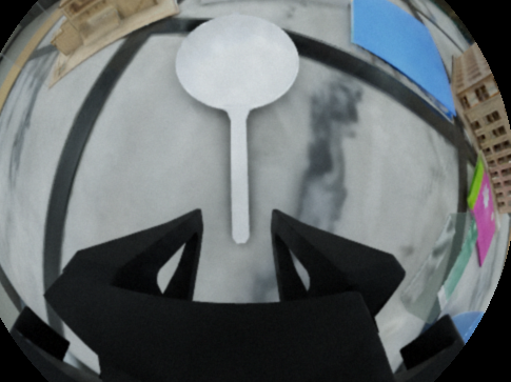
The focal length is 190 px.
* **jaws-to-white round utensil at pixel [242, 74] translation (centimeters; positive means right and up and forward):** (0.4, 9.5, 11.4)
* **the blue folder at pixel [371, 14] side relative to gripper (left/right):** right
* **the spot at pixel [268, 154] horizontal side vs hand:** right
* **the spot at pixel [198, 86] sideways correction (centimeters; count right as positive):** -3.7
